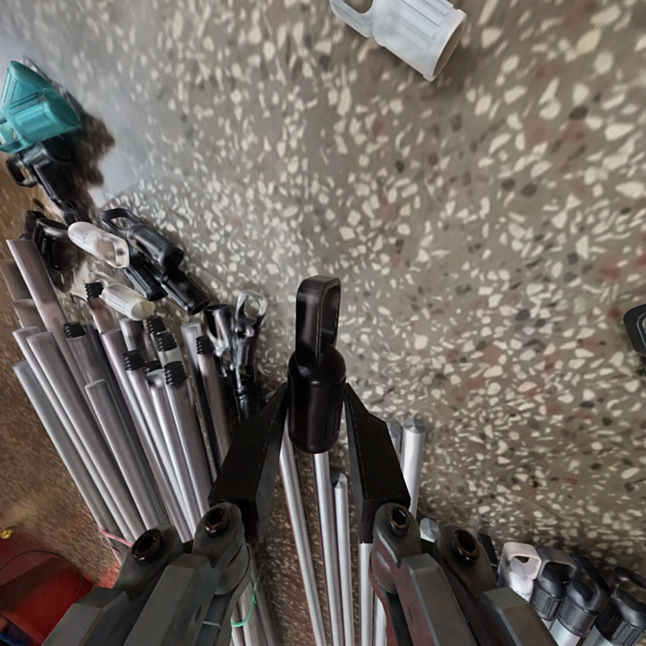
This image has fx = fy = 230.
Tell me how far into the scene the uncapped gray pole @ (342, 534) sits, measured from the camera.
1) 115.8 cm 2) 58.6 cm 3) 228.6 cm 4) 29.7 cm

4) 29.7 cm

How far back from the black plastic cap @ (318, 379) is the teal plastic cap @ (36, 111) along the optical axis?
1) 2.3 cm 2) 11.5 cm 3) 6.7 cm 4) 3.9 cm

2) 11.5 cm

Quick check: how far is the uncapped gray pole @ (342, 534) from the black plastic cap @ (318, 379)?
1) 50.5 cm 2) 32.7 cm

2) 32.7 cm

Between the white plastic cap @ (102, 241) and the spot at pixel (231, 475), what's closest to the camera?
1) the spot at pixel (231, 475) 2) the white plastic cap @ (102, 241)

1) the spot at pixel (231, 475)

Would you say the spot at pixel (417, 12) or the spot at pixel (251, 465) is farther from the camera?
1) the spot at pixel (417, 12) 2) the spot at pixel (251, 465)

1) the spot at pixel (417, 12)

